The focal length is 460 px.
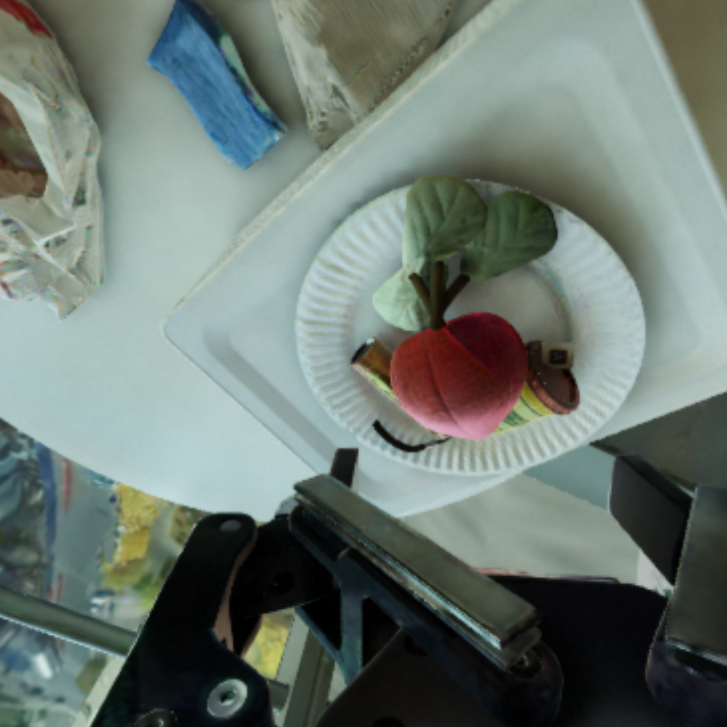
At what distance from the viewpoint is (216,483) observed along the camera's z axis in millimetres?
720

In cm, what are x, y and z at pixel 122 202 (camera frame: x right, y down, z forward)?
(-24.3, -16.3, 47.7)

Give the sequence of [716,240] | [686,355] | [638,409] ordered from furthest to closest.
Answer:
1. [638,409]
2. [686,355]
3. [716,240]

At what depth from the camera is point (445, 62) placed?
8.85 inches

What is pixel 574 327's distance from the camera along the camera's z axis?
0.293 m

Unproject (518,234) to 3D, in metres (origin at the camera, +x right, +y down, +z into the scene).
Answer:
(0.084, -0.070, 0.246)

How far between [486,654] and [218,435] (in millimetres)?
634

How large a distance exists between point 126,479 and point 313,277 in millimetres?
628

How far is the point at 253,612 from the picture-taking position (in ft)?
0.346

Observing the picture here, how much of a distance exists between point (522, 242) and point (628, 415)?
0.531 feet

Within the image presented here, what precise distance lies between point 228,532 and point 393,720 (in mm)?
53

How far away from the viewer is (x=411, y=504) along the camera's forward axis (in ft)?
1.375

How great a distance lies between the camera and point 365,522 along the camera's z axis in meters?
0.090

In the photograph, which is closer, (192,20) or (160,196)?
(192,20)

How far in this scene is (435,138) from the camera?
0.245m

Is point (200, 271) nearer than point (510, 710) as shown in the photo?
No

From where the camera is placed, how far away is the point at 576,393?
11.43 inches
